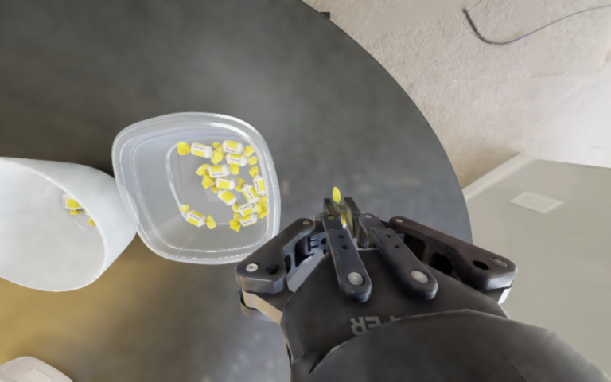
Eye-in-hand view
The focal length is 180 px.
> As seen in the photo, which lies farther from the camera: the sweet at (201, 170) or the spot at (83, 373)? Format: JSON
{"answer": "spot at (83, 373)"}
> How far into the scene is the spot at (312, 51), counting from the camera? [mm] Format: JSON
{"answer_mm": 198}
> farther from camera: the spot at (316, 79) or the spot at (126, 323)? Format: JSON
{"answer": "spot at (126, 323)"}
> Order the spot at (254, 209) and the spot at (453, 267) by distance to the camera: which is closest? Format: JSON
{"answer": "spot at (453, 267)"}
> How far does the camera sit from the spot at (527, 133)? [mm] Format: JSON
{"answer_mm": 919}
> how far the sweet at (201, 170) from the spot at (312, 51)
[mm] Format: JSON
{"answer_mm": 195}
